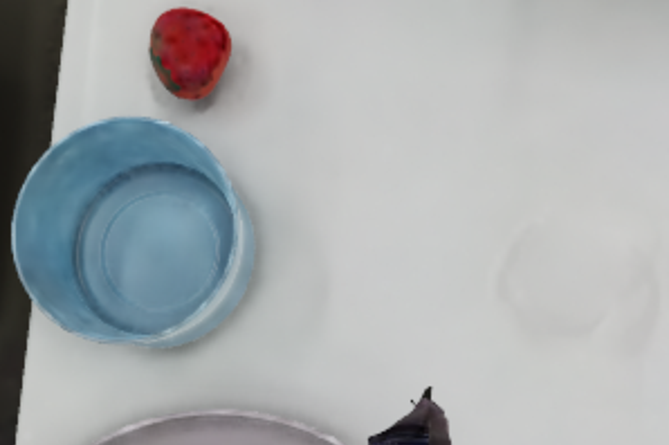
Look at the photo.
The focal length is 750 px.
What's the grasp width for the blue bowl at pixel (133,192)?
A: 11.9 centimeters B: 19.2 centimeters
A

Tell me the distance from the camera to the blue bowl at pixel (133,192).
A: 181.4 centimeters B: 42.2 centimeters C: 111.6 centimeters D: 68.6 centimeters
B

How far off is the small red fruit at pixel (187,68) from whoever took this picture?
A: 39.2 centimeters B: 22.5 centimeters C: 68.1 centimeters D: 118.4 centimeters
A

